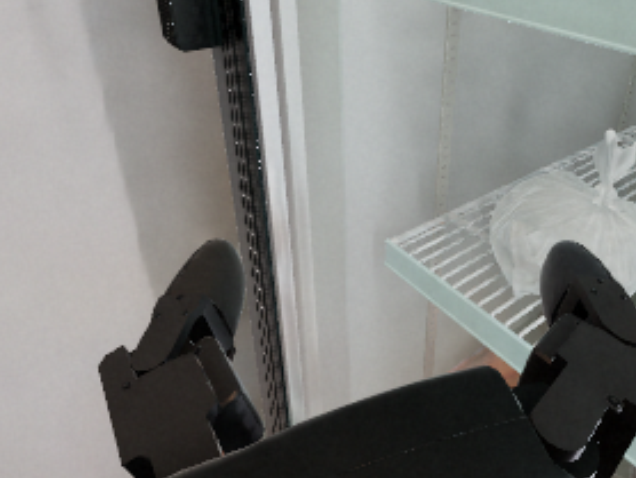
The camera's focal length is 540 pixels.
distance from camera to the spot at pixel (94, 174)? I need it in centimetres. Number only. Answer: 65.4
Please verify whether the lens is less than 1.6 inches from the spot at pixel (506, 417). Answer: no
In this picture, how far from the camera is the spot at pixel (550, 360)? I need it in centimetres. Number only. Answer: 12.4
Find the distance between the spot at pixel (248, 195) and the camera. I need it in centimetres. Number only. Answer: 46.8
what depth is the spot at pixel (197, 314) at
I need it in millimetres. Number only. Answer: 163
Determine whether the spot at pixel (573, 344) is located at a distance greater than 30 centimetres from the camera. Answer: no
